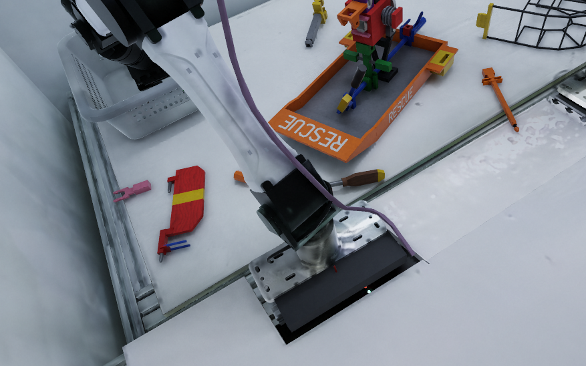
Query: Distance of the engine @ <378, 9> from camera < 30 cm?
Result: Nope.
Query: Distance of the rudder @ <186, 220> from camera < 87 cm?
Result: Yep.
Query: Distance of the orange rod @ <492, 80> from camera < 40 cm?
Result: Nope.
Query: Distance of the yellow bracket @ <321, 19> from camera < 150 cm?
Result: Yep.
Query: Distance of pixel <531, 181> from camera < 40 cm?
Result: Nope.
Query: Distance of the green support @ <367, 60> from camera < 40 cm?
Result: Nope.
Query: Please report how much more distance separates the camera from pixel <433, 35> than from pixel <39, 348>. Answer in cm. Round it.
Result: Approx. 37 cm.
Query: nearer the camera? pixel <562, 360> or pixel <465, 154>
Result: Pixel <562, 360>.
